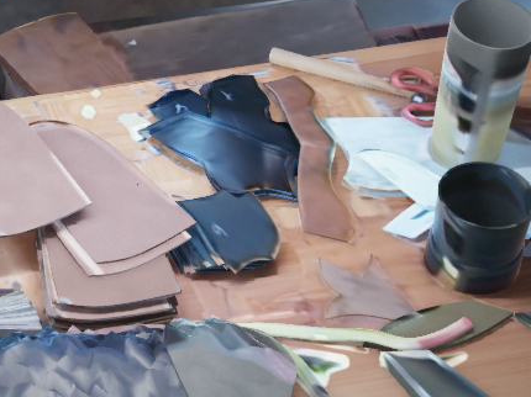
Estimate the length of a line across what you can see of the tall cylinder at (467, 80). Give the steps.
True span ≈ 11.3 cm
Edges: (440, 76), (519, 89)
Apparent span = √((519 - 440)² + (89 - 76)²) = 80 px
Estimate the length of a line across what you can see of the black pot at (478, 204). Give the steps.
True span ≈ 18.7 cm
Edges: (465, 293), (493, 162)
Apparent span = √((493 - 465)² + (293 - 162)²) = 134 px
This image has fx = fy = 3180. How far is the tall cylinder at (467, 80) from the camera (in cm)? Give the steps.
Distance from the camera = focal length × true span / apparent span = 3180 × 11.3 / 80 = 449.2 cm
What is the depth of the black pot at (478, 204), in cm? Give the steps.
Distance from the camera = focal length × true span / apparent span = 3180 × 18.7 / 134 = 443.8 cm
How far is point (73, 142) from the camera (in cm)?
448.6
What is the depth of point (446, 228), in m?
4.37
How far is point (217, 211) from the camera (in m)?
4.43
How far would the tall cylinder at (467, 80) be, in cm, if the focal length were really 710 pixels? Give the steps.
Distance from the camera = focal length × true span / apparent span = 710 × 11.3 / 80 = 100.3 cm
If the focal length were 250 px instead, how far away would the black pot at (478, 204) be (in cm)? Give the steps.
Distance from the camera = focal length × true span / apparent span = 250 × 18.7 / 134 = 34.9 cm
